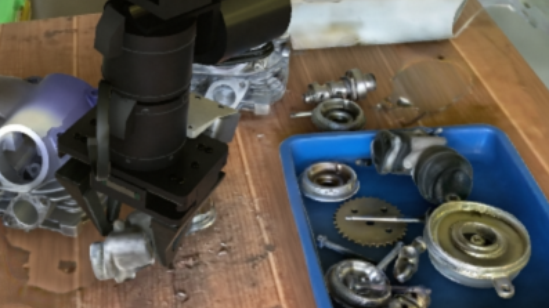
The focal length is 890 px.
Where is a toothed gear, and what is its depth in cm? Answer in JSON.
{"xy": [367, 234], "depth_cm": 68.7}
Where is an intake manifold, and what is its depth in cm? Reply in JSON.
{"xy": [443, 174], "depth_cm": 69.1}
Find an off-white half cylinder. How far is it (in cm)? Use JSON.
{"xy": [389, 11], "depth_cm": 90.7}
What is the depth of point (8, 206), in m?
0.713
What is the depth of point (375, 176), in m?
0.750
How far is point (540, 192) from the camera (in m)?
0.676
